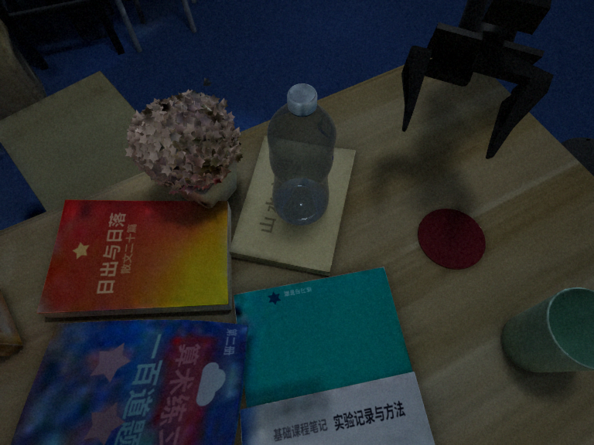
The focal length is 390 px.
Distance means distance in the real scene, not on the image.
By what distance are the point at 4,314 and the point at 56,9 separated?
1.429m

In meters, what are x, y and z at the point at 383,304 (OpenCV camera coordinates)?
(0.106, 0.100, 0.473)

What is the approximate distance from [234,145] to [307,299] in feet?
0.674

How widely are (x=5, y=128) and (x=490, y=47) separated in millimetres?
1090

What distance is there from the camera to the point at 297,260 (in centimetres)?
50.2

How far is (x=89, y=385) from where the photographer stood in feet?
1.385

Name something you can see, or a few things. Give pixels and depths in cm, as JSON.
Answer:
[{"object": "red round coaster", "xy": [453, 246], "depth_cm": 52.4}, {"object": "red-yellow book", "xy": [131, 242], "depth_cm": 50.0}, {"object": "teal white book", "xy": [356, 348], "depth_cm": 45.3}, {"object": "potted pink flower plant", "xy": [192, 150], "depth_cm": 41.2}, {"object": "clear water bottle", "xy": [309, 168], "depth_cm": 39.3}]

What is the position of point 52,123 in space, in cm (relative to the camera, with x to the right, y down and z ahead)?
(-61.4, -24.9, 97.1)

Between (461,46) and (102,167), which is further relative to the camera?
(102,167)

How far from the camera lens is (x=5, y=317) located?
0.472 metres

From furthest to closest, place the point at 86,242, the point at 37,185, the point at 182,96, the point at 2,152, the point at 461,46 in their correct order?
the point at 2,152 > the point at 37,185 > the point at 86,242 > the point at 182,96 > the point at 461,46

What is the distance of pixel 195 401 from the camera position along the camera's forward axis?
0.418m

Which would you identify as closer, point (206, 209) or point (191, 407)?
point (191, 407)

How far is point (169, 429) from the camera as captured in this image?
1.330 ft

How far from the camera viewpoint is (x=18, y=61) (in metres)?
1.379

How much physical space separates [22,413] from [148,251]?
8.42 inches

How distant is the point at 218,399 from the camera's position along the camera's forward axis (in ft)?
1.381

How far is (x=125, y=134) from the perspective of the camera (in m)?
0.956
